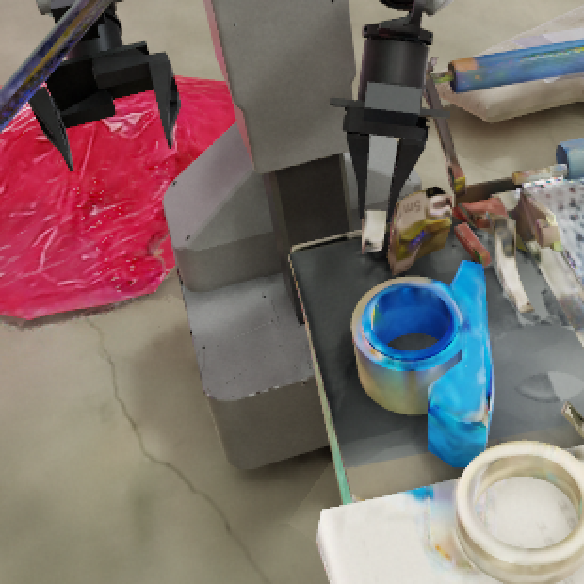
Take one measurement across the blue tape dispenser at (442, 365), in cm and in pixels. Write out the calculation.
Real span ≈ 11.3 cm
Edges: (358, 373), (491, 361)
Span in pixels = √((491 − 358)² + (373 − 361)²) = 134 px
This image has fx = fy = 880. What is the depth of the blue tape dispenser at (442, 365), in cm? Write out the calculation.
Distance from the camera = focal length × real span / span in pixels = 880 × 11.3 / 134 = 74.2 cm
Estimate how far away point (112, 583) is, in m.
1.475
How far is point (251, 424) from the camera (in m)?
1.485
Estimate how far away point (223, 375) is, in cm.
148.3
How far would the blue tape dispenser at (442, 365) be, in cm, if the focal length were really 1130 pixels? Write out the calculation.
Distance from the camera = focal length × real span / span in pixels = 1130 × 11.3 / 134 = 95.3 cm
